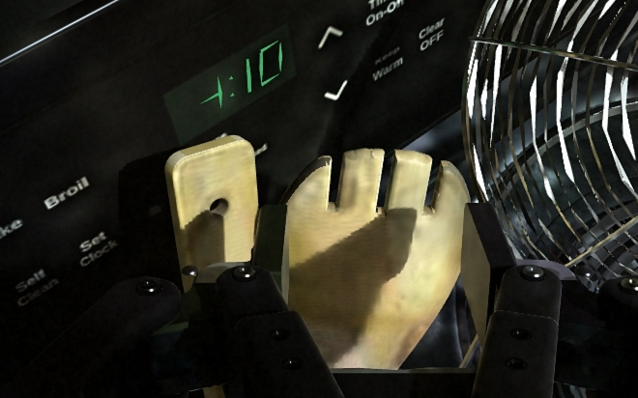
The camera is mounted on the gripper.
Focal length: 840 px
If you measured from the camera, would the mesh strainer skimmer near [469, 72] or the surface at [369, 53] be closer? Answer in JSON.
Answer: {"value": "mesh strainer skimmer near [469, 72]"}
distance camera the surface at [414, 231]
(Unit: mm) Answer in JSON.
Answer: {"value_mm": 243}
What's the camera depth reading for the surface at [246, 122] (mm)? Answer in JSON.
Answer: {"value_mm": 291}
